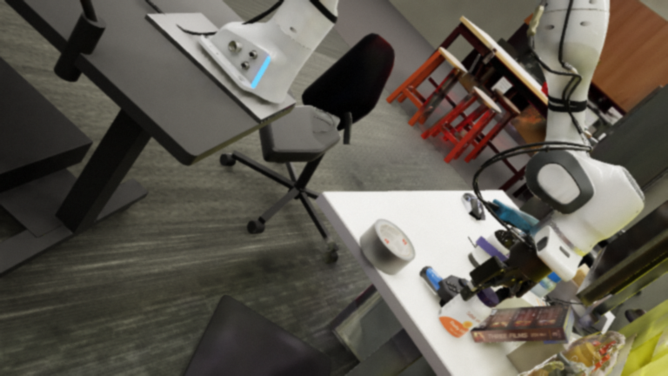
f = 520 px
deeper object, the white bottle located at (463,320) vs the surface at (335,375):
surface at (335,375)
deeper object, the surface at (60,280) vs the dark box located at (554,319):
surface at (60,280)
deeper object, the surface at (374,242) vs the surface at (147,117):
surface at (374,242)
